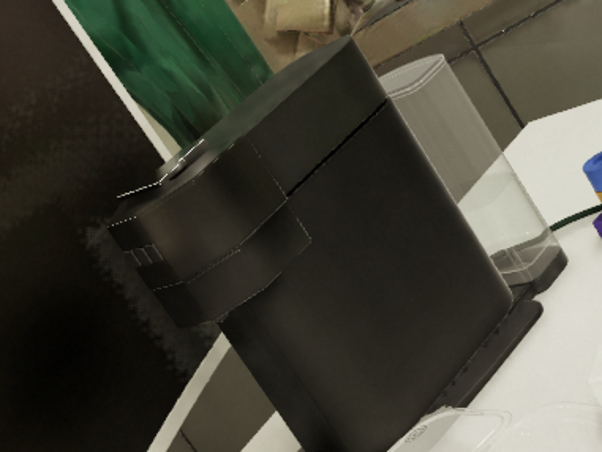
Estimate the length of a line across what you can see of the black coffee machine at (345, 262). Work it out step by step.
Actual size ≈ 31.2 cm
Endpoints: (215, 125), (475, 398)
Size in pixels = √((475 - 215)² + (398 - 125)²) = 377 px
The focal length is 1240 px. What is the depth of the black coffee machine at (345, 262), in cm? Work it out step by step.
Depth = focal length · actual size / size in pixels = 1240 · 31.2 / 377 = 102.6 cm
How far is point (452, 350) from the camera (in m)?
1.051
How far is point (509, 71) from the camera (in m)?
2.066
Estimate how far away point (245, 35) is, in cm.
176.3
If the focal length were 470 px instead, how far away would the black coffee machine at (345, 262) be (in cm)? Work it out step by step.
Depth = focal length · actual size / size in pixels = 470 · 31.2 / 377 = 38.9 cm
